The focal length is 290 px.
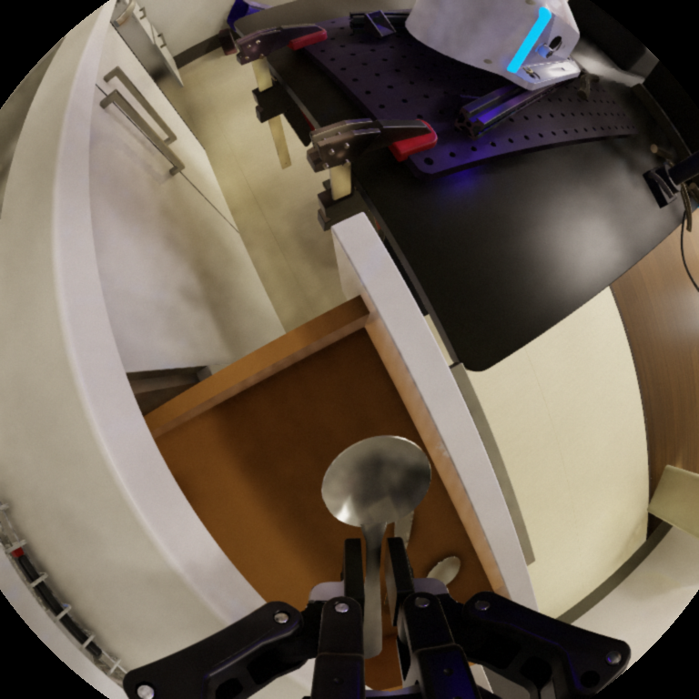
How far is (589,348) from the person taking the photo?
0.925 meters

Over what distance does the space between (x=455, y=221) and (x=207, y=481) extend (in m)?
0.335

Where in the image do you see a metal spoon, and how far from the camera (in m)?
(386,479), 0.108 m

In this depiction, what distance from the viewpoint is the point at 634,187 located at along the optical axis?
209 mm

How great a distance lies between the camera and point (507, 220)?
0.210 m

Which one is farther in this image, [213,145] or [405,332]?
[213,145]

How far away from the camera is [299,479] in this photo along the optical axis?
0.828 ft

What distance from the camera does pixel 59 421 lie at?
0.317ft

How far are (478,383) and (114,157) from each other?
1083mm

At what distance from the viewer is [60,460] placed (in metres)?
0.096

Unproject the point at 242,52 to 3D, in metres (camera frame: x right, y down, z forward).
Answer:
(-0.114, -0.317, 0.180)

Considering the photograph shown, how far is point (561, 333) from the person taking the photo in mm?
929

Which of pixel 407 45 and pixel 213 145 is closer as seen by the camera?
pixel 407 45

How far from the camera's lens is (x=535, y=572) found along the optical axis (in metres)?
0.915

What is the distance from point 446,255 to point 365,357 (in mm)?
109

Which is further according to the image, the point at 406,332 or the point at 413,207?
the point at 413,207

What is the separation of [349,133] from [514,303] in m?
0.180

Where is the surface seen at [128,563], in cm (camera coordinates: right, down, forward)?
(-12.0, 11.6, 9.5)
